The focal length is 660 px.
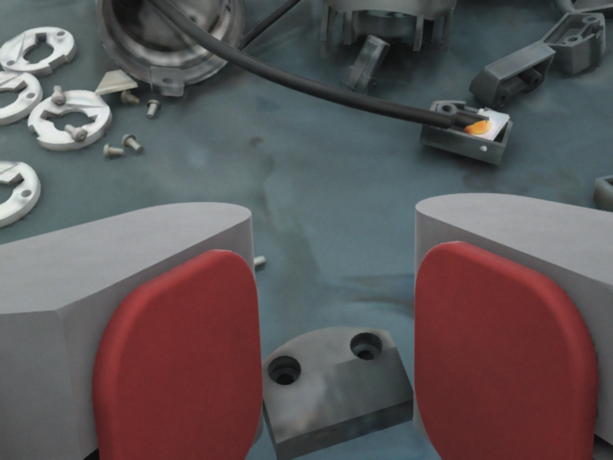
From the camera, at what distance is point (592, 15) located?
0.710 feet

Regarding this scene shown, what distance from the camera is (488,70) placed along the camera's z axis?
193 mm

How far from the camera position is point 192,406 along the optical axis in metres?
0.077

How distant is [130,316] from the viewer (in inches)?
2.60

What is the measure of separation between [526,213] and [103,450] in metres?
0.060

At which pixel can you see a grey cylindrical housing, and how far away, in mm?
(136, 38), 215 mm

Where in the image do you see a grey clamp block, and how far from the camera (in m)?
(314,390), 0.103 m

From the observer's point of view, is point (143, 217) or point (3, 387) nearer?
point (3, 387)

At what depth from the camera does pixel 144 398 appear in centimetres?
6.9

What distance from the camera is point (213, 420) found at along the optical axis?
0.269 feet

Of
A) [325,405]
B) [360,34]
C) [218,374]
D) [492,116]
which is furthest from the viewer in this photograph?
[360,34]

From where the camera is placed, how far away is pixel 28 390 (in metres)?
0.062

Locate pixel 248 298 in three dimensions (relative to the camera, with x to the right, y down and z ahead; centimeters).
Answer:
(-0.8, 0.9, 8.8)

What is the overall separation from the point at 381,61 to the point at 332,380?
12.2 centimetres

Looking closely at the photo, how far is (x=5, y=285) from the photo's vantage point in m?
0.067

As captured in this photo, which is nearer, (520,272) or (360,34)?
(520,272)

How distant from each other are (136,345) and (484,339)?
0.128 ft

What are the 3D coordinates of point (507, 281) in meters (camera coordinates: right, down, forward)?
(0.022, 0.006, 0.072)

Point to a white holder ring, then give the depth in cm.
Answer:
(53, 36), 23.1 cm
